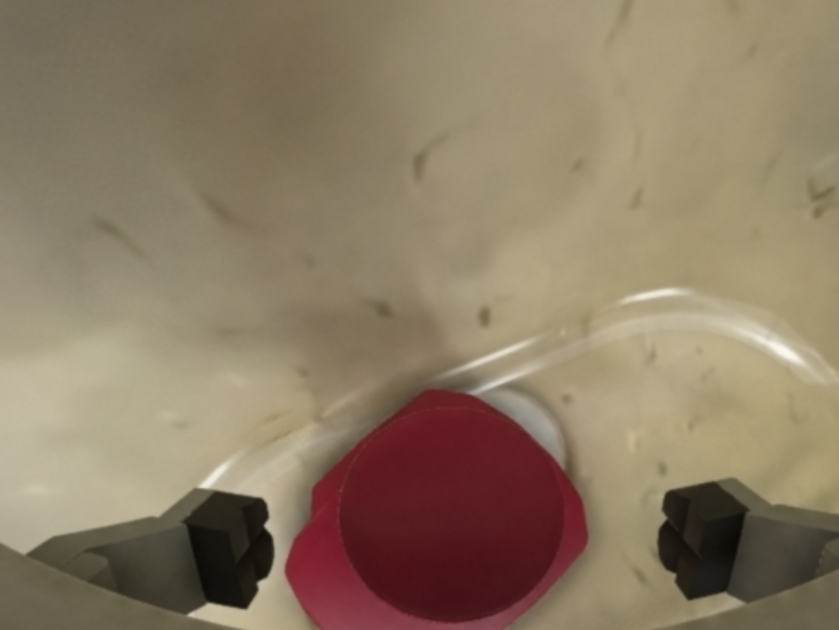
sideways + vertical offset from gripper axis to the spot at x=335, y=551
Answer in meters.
To line the gripper up with the spot at x=335, y=551 in its own frame, it should move 0.05 meters to the left and 0.06 meters down.
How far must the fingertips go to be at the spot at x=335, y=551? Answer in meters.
0.11 meters.
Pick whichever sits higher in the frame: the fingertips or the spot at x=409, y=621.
The fingertips are higher in the frame.
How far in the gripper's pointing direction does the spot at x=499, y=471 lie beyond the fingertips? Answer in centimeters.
1 centimeter.
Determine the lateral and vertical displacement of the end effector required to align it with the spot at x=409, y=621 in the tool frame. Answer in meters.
You'd move 0.02 meters to the left and 0.08 meters down.
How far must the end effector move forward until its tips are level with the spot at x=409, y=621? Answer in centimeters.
7 centimeters.
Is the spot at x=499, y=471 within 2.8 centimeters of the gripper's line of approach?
Yes.
